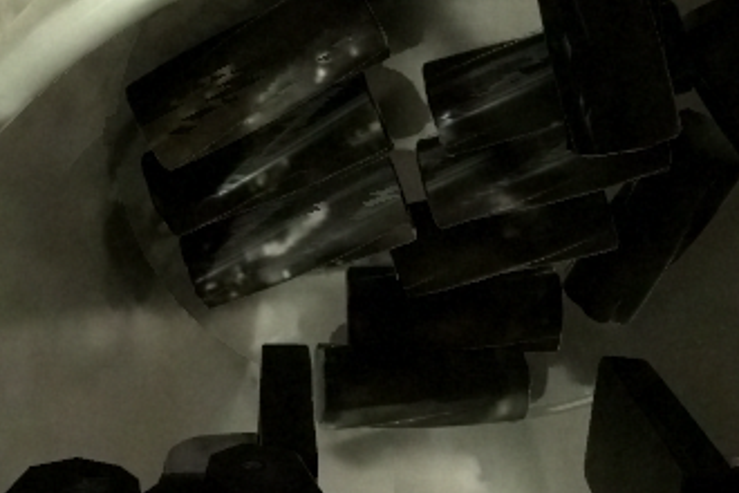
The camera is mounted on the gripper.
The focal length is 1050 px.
- What is the remaining forward travel for the fingers to reach the spot at (489, 240)? [mm]
- About 12 mm.
- What's the camera depth reading for the spot at (466, 393)? [mm]
- About 187 mm.
- Find the left/right offset of the spot at (489, 240) relative to the tips of the gripper. [mm]
- Right 9 mm.
- Estimate the vertical offset, in the end effector's frame, from the end-effector axis to the spot at (489, 240). [mm]
- Up 24 mm.
